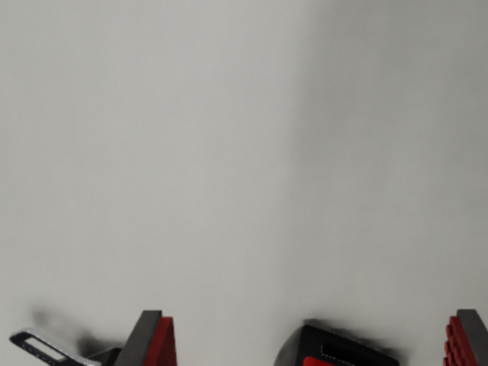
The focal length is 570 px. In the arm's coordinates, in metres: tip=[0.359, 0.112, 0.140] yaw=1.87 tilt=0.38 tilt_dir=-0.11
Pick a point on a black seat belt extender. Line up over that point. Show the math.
Black seat belt extender: pixel (112, 356)
Spot straight below the gripper: (336, 170)
Error right in the picture ~ -0.113 m
Error up in the picture ~ -0.144 m
Picture right, in the arm's axes = (cos(yaw), sin(yaw)) = (cos(1.87), sin(1.87)) = (-0.295, 0.956)
Picture up, in the arm's axes = (-sin(yaw), cos(yaw)) = (-0.956, -0.295)
Move = error right * picture right + error up * picture up = -0.113 * (-0.295, 0.956) + (-0.144) * (-0.956, -0.295) = (0.171, -0.066) m
New position = tip + move = (0.359, 0.112) + (0.171, -0.066) = (0.530, 0.046) m
Distance to move = sqrt(0.171**2 + (-0.066)**2) = 0.183 m
Lined up before moving (within 0.02 m)? 0.183 >= 0.02, so no
